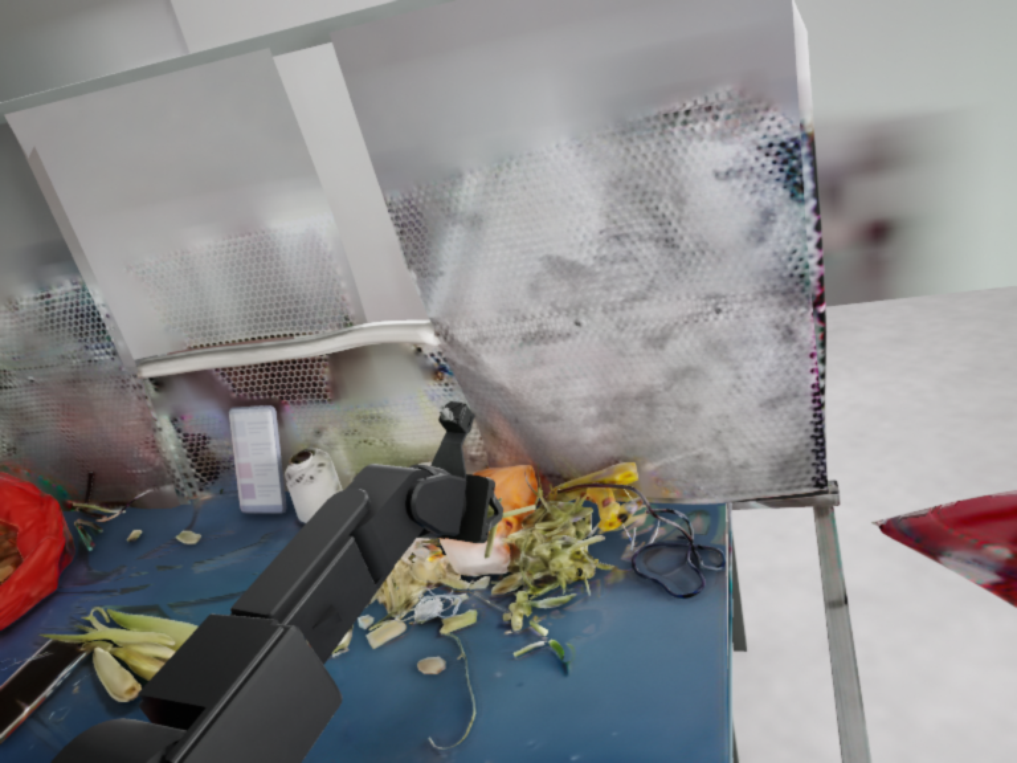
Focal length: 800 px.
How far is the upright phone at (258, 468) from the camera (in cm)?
120.7
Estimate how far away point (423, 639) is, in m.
0.895
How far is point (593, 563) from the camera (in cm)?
92.0
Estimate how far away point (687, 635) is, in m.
0.814
